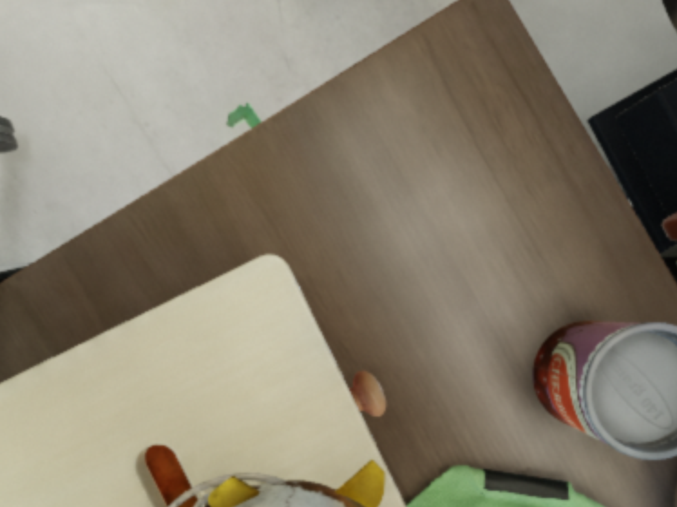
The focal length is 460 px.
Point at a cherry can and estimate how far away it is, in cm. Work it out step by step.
Position in the image: (571, 341)
Opposite edges: (564, 423), (592, 320)
Size in the image = sqrt((592 - 564)^2 + (423 - 320)^2) = 107 px
Physical size ≈ 5.8 cm
Depth = focal length * physical size / size in the image = 460 * 5.8 / 107 = 24.9 cm
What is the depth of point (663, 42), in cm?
98.0
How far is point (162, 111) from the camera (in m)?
0.972
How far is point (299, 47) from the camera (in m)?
0.973
